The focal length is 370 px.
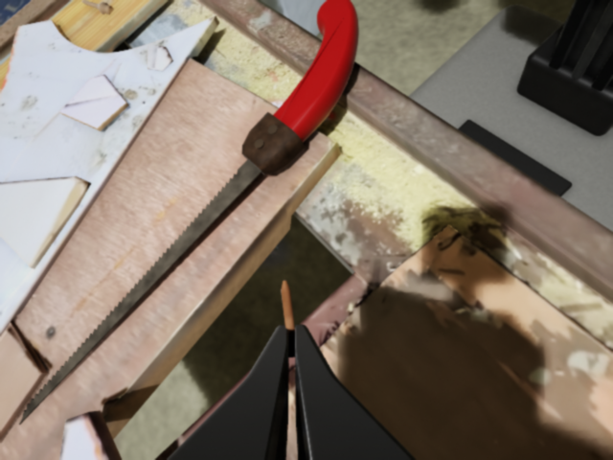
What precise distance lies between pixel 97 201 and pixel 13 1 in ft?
4.244

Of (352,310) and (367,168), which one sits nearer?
(352,310)

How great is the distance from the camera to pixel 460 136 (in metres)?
0.240

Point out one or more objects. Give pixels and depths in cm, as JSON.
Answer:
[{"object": "red-handled hand saw", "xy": [295, 125], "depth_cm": 24.5}, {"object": "white scrap", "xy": [23, 217], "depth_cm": 29.8}]

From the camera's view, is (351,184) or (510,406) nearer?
(510,406)

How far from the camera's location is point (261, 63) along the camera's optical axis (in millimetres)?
328

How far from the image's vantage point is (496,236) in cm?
22.3

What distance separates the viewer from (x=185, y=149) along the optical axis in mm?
292

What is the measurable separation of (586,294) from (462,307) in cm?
6.5

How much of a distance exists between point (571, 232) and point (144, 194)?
28.5cm

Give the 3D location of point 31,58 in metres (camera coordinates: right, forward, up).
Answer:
(-0.286, 0.385, 0.178)

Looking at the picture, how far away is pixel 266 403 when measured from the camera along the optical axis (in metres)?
0.067

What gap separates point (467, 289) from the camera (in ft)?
0.690

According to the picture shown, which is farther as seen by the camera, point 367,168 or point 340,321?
point 367,168

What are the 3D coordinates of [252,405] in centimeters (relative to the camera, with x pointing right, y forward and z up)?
(-1.0, 6.7, -3.2)

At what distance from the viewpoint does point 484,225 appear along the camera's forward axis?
227mm

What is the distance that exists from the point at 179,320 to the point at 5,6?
1433mm

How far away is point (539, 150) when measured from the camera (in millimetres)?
615
